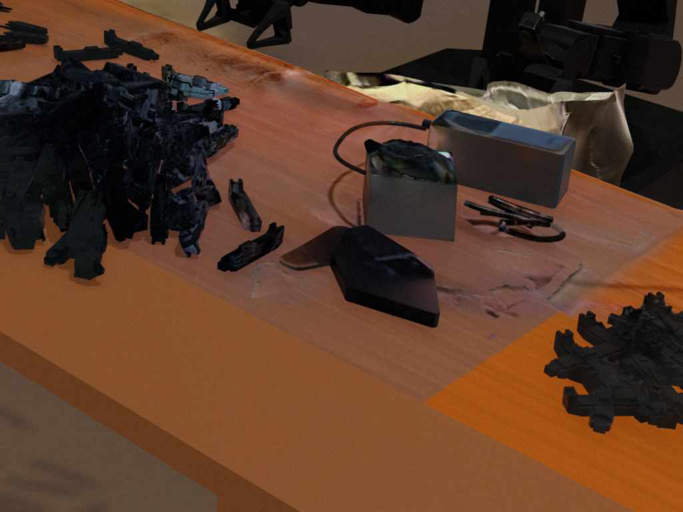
Checking: how far is the grey power adapter at (491, 169) from my camera right now?
[A] 2.394 m
[B] 1.197 m
B

If I'm looking through this camera, how far away is the surface at (119, 67)?
[A] 1.294 m
[B] 2.697 m
[C] 5.621 m
[D] 0.621 m
A

Would you say the surface at (400, 167) sits under 2.4 m away from the camera?
[A] Yes
[B] No
A

